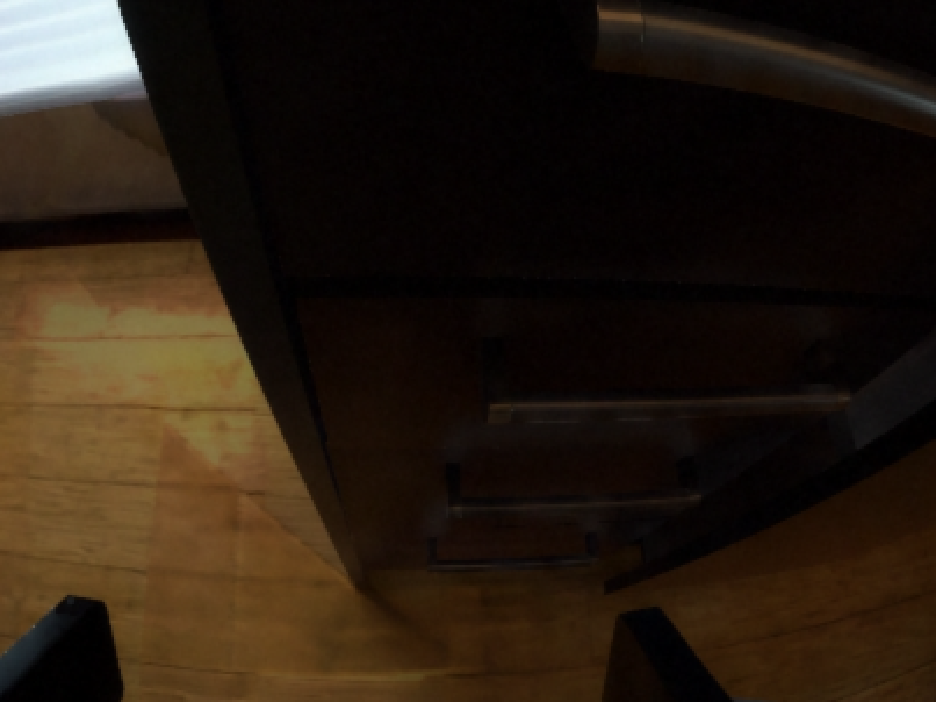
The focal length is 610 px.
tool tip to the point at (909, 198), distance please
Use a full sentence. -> From the end effector fingertips to the point at (909, 198) it is 22.0 cm.
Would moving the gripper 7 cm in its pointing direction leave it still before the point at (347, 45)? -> Nope
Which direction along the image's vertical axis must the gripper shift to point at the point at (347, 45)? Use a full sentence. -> Aiming the end effector at the point at (347, 45) requires, in the camera image, a move up.
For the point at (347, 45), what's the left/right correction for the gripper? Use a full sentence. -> The side offset from the fingertips to the point at (347, 45) works out to 0.4 cm left.
